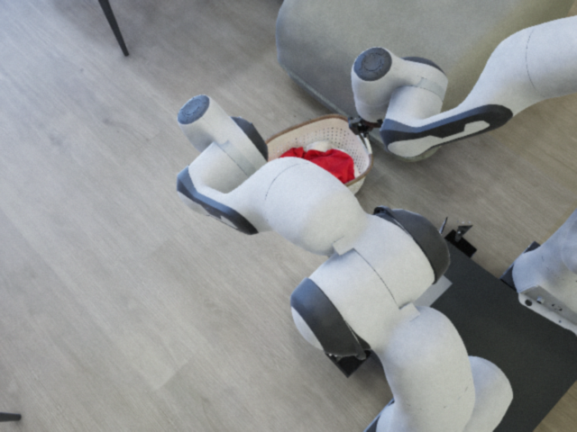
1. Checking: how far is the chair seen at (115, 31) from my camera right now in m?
approx. 1.72 m
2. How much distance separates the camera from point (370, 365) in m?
approx. 1.33 m
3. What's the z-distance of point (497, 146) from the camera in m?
approx. 1.59 m
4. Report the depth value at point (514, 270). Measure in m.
approx. 1.27 m
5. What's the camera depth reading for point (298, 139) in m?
approx. 1.51 m
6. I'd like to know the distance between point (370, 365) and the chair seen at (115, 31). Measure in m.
approx. 1.32 m
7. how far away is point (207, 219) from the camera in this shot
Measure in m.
approx. 1.52 m
